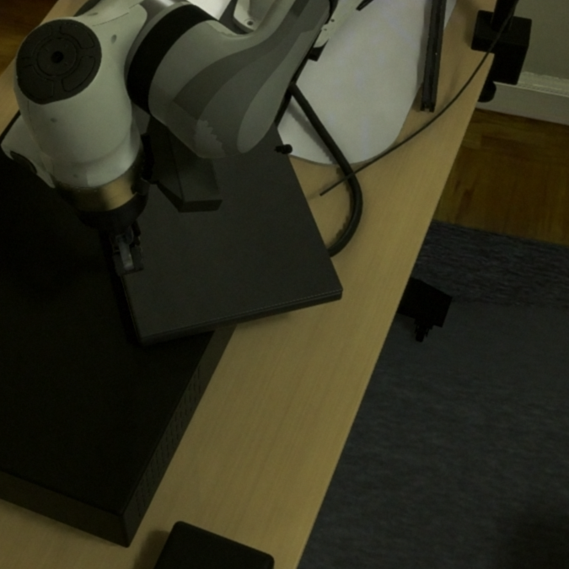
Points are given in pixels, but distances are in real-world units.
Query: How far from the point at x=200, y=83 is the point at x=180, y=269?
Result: Roughly 14.7 in
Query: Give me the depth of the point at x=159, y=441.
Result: Roughly 43.6 in
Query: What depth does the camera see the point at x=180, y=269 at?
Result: Roughly 47.2 in
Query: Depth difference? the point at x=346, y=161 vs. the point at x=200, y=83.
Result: Roughly 22.2 in
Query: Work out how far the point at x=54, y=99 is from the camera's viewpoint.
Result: Roughly 32.6 in
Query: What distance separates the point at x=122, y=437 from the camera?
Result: Roughly 43.4 in
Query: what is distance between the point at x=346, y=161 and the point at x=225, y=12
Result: Roughly 12.7 in
